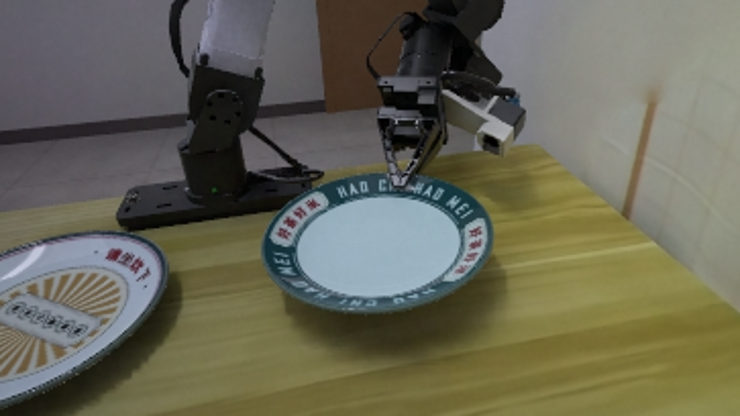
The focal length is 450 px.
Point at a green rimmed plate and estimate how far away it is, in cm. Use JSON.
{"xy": [396, 233], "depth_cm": 39.7}
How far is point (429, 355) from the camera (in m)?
0.324
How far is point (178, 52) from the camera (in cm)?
47.3
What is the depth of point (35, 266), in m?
0.396
